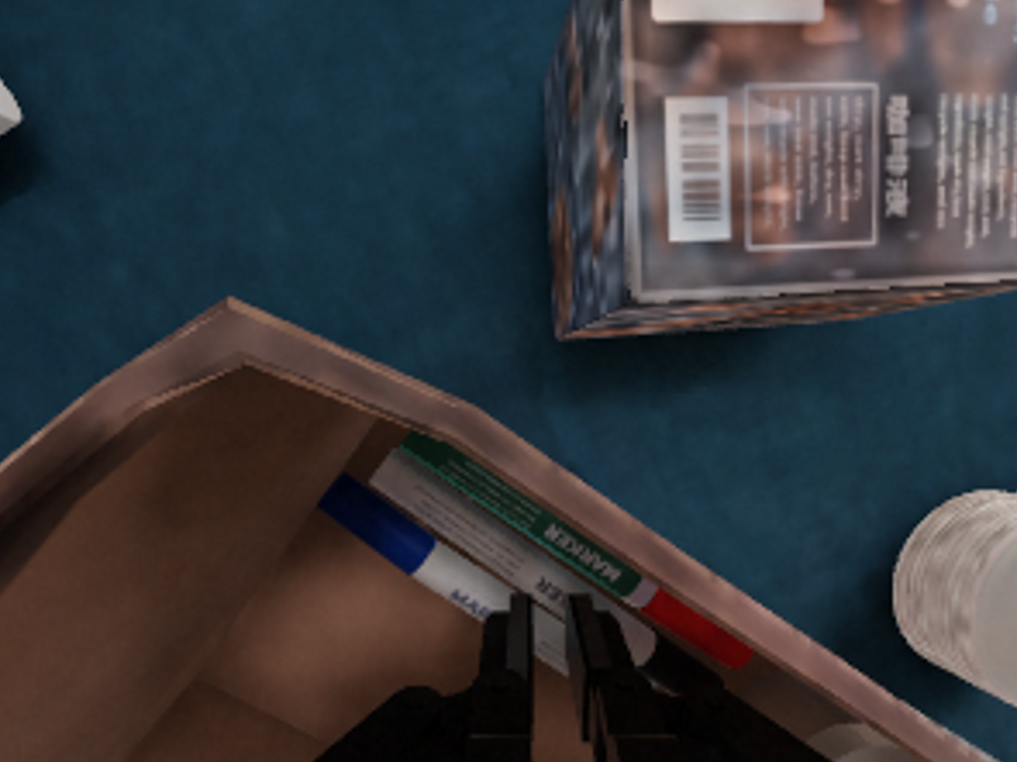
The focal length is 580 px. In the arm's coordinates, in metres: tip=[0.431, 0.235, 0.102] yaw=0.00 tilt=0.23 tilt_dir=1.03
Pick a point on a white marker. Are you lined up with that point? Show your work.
White marker: pixel (436, 570)
Going straight down, the gripper lands at: (530, 590)
Gap right in the image ≈ -0.033 m
Gap up in the image ≈ 0.014 m
Image right, in the arm's axes = (cos(yaw), sin(yaw)) = (cos(0.00), sin(0.00)) = (1.000, 0.000)
Image up, in the arm's axes = (-sin(yaw), cos(yaw)) = (0.000, 1.000)
Move = gap right × image right + gap up × image up = -0.033 × (1.000, 0.000) + 0.014 × (0.000, 1.000) = (-0.033, 0.014) m
New position = tip + move = (0.431, 0.235) + (-0.033, 0.014) = (0.398, 0.249) m
Distance to move = √((-0.033)² + 0.014²) = 0.036 m
Lined up (within 0.02 m)? 0.036 ≥ 0.02, so no
